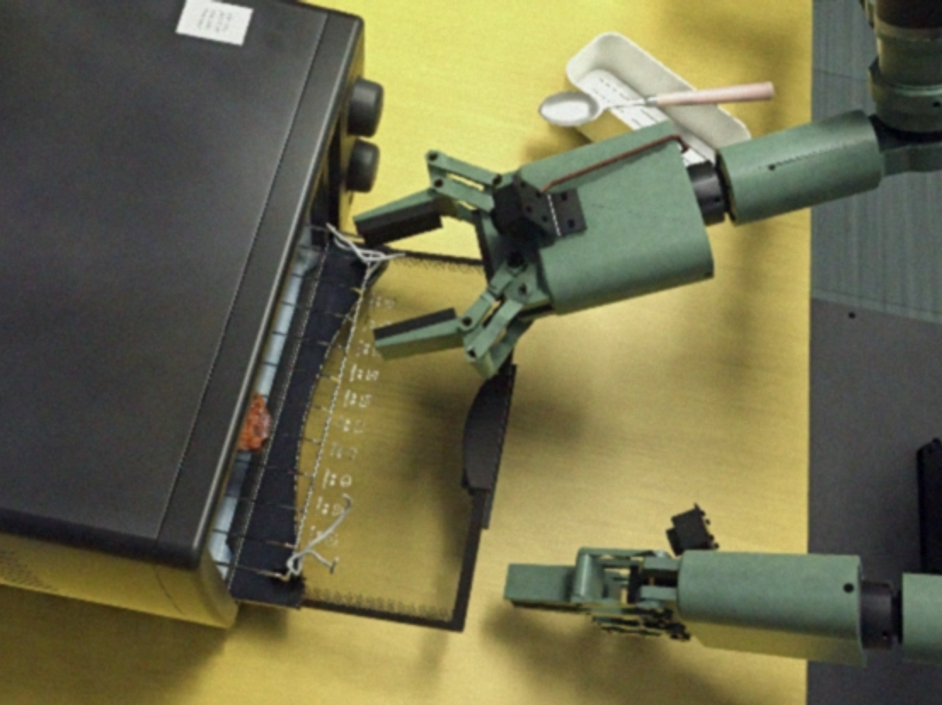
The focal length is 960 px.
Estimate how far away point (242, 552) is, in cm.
59.8
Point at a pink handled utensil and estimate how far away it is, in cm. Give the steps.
Location: (573, 113)
Edge pixels: (538, 109), (771, 99)
Apparent size = √((771 − 538)² + (109 − 99)²) = 233 px
Physical size ≈ 19.2 cm
Depth = focal length × physical size / apparent size = 960 × 19.2 / 233 = 79.1 cm
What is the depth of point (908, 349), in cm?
123.6
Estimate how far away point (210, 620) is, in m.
0.546
